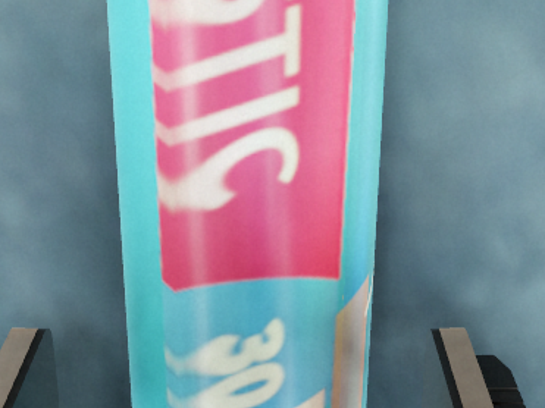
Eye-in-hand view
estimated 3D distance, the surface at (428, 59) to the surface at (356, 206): 0.043 m.
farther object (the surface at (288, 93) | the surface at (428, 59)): The surface at (428, 59).
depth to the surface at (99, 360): 0.213 m.
